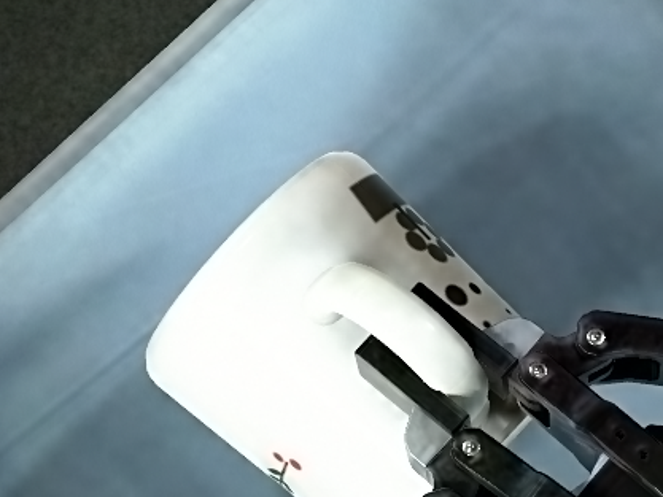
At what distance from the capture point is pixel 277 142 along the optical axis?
0.816m

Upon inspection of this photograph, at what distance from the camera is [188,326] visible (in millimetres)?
682

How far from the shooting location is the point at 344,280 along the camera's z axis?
64.5 cm

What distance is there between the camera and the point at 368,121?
2.697 ft

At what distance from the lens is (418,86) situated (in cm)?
82.5

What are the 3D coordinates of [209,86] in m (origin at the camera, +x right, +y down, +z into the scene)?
(-0.043, -0.058, 0.806)

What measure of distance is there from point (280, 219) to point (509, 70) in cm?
18.2

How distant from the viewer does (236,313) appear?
676mm

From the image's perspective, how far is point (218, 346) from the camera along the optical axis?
0.681 m

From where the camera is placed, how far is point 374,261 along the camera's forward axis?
2.234ft

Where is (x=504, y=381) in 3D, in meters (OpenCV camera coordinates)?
(0.049, 0.038, 0.637)

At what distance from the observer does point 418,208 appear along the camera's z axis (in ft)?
2.704

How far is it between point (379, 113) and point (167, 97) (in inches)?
3.06

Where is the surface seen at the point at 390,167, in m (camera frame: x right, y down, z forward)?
(0.022, -0.030, 0.824)
